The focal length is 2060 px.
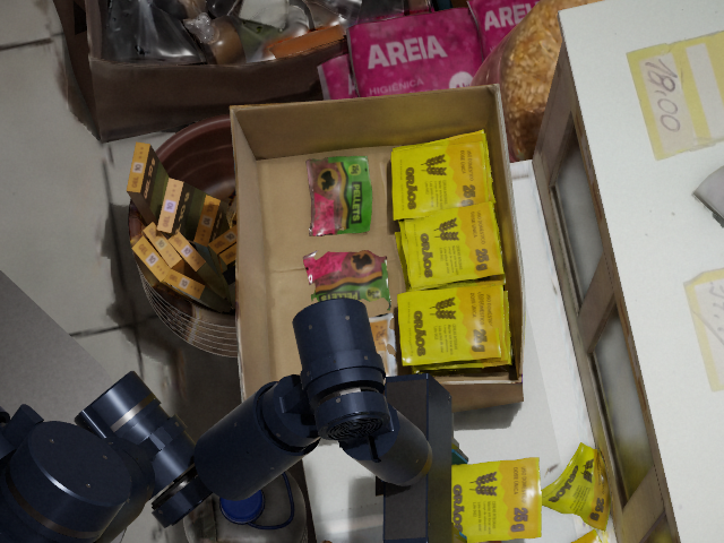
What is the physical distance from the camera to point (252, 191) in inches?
88.88

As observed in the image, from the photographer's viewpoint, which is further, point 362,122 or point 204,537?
point 204,537

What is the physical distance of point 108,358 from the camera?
9.625ft

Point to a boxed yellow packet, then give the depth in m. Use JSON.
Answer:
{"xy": [449, 249], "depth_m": 2.206}

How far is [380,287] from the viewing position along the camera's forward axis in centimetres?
225.5

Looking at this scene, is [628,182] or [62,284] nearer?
[628,182]

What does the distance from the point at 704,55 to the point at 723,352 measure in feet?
0.911

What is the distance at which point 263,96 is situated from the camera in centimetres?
284.4

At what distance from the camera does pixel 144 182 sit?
2.623m

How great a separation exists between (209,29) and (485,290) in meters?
0.799

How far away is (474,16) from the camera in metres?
2.662

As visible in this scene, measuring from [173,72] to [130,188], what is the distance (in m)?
0.220

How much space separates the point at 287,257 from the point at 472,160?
0.233 m

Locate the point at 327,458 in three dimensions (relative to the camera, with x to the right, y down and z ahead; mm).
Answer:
(-37, 201, 2215)

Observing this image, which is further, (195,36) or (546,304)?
(195,36)

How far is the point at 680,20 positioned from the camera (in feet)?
6.217

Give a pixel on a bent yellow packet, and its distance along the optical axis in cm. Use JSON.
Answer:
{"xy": [586, 476], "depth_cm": 215.6}

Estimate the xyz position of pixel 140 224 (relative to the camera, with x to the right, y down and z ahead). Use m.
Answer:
(-0.292, -0.062, 2.723)

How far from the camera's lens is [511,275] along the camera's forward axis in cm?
214.3
